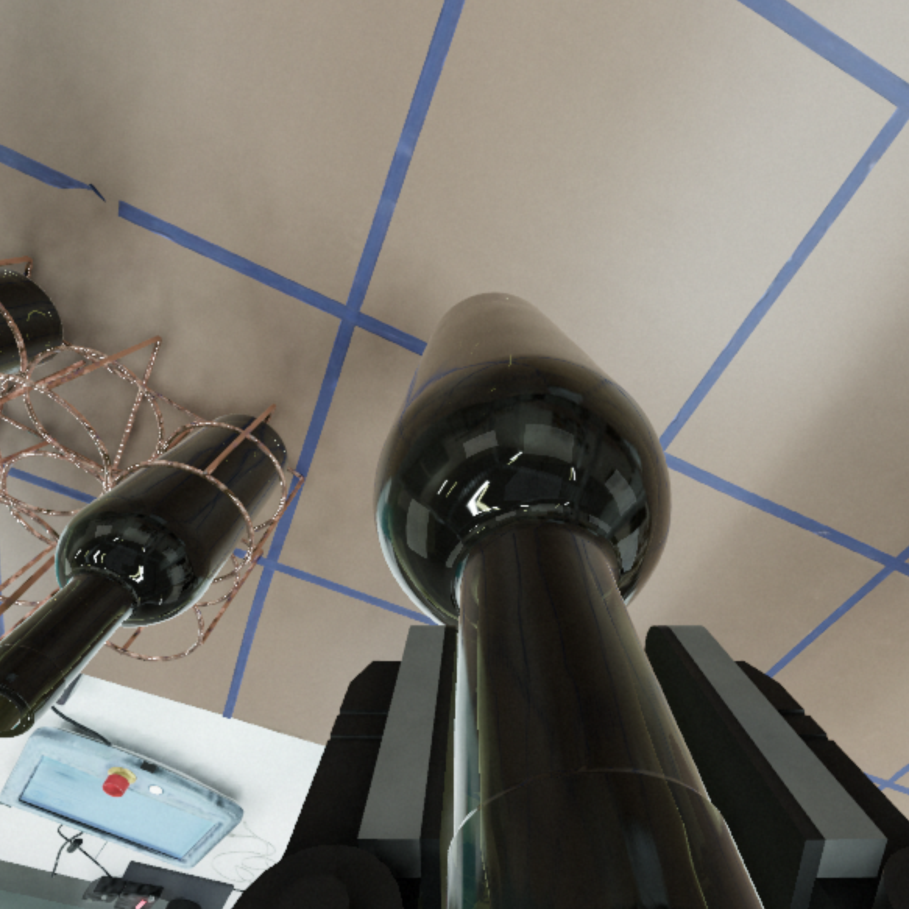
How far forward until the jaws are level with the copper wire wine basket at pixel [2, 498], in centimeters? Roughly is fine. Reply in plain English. Along where the gripper points, the separation between its tips and the copper wire wine basket at pixel [2, 498] is 23 cm.
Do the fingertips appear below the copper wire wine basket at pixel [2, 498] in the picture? Yes.
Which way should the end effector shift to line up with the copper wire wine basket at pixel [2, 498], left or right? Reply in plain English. The side of the gripper that the copper wire wine basket at pixel [2, 498] is on is the left.
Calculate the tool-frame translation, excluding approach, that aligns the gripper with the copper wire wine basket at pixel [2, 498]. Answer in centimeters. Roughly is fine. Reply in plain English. To center the copper wire wine basket at pixel [2, 498] on the tool axis, the gripper moves 29 cm left and 4 cm down.
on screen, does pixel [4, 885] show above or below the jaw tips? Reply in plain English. In the picture, pixel [4, 885] is below the jaw tips.
